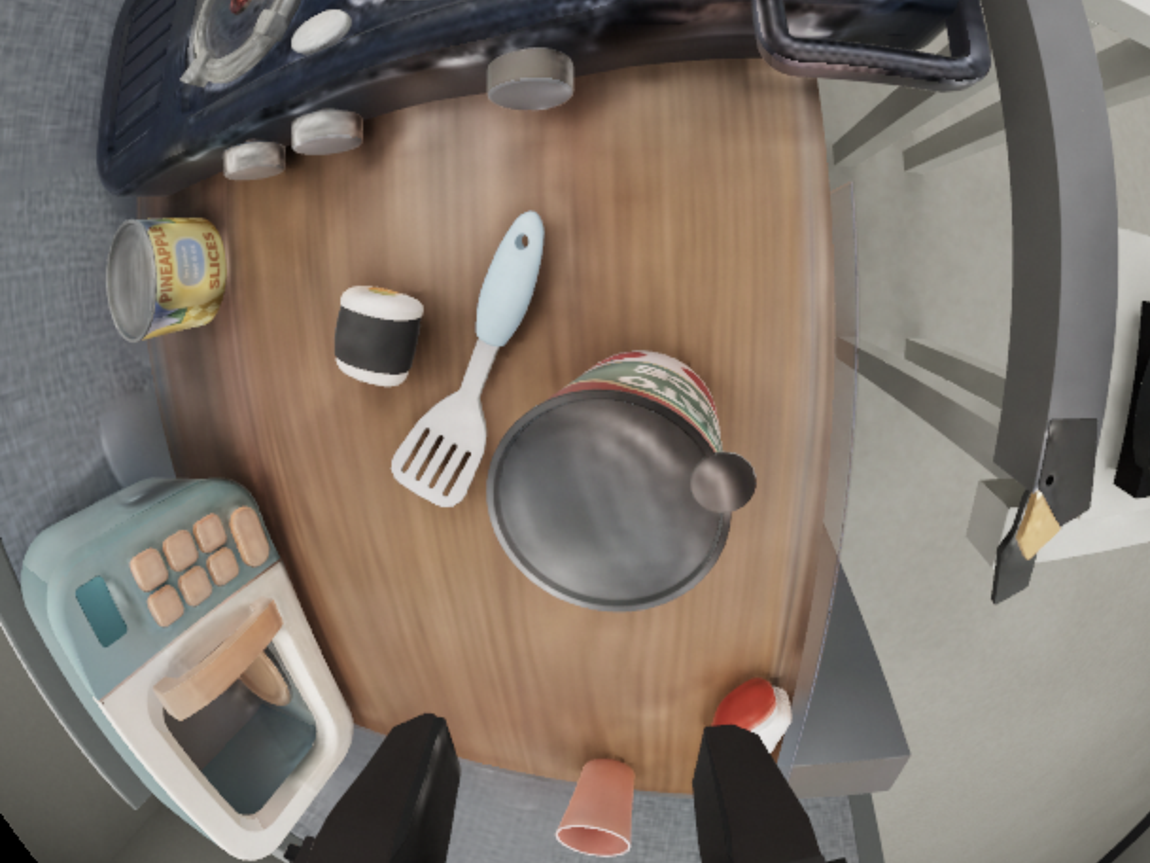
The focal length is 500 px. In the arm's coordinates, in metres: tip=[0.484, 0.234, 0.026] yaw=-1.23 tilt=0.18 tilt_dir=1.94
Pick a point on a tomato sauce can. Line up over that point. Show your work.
Tomato sauce can: pixel (581, 487)
Going straight down, the gripper lands at: (641, 511)
Offset right in the picture ≈ -0.009 m
Offset up in the picture ≈ 0.044 m
Picture right, in the arm's axes = (cos(yaw), sin(yaw)) = (cos(-1.23), sin(-1.23)) = (0.334, -0.942)
Picture up, in the arm's axes = (-sin(yaw), cos(yaw)) = (0.942, 0.334)
Move = offset right × picture right + offset up × picture up = -0.009 × (0.334, -0.942) + 0.044 × (0.942, 0.334) = (0.038, 0.023) m
Target = tip + move = (0.484, 0.234) + (0.038, 0.023) = (0.522, 0.257) m
Length of the move = √(0.038² + 0.023²) = 0.044 m
Lined up to begin with (within 0.02 m)? 0.044 ≥ 0.02, so no
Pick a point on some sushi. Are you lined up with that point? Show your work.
Sushi: pixel (384, 324)
Going straight down, the gripper lands at: (641, 511)
Offset right in the picture ≈ -0.091 m
Offset up in the picture ≈ 0.080 m
Picture right, in the arm's axes = (cos(yaw), sin(yaw)) = (cos(-1.23), sin(-1.23)) = (0.334, -0.942)
Picture up, in the arm's axes = (-sin(yaw), cos(yaw)) = (0.942, 0.334)
Move = offset right × picture right + offset up × picture up = -0.091 × (0.334, -0.942) + 0.080 × (0.942, 0.334) = (0.045, 0.112) m
Target = tip + move = (0.484, 0.234) + (0.045, 0.112) = (0.529, 0.346) m
Length of the move = √(0.045² + 0.112²) = 0.121 m
Lined up (within 0.02 m)? 0.121 ≥ 0.02, so no
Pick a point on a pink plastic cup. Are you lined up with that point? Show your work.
Pink plastic cup: pixel (591, 816)
Going straight down, the gripper lands at: (641, 511)
Offset right in the picture ≈ -0.015 m
Offset up in the picture ≈ -0.170 m
Picture right, in the arm's axes = (cos(yaw), sin(yaw)) = (cos(-1.23), sin(-1.23)) = (0.334, -0.942)
Picture up, in the arm's axes = (-sin(yaw), cos(yaw)) = (0.942, 0.334)
Move = offset right × picture right + offset up × picture up = -0.015 × (0.334, -0.942) + (-0.170) × (0.942, 0.334) = (-0.165, -0.043) m
Target = tip + move = (0.484, 0.234) + (-0.165, -0.043) = (0.319, 0.191) m
Length of the move = √((-0.165)² + (-0.043)²) = 0.171 m
Lined up (within 0.02 m)? 0.171 ≥ 0.02, so no
